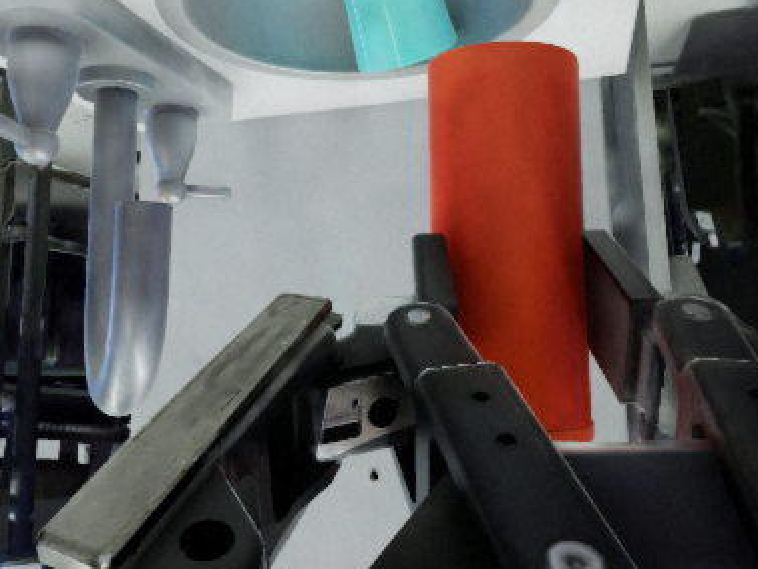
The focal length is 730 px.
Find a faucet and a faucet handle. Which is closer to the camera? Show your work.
Faucet: at (129, 372), depth ~ 24.9 cm
Faucet handle: at (41, 49), depth ~ 28.2 cm
Compare the depths: 24.9 < 28.2
Answer: faucet
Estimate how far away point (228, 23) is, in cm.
34.2
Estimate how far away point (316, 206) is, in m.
0.43
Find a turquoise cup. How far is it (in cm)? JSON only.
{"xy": [397, 17], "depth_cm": 31.7}
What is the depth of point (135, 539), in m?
0.07
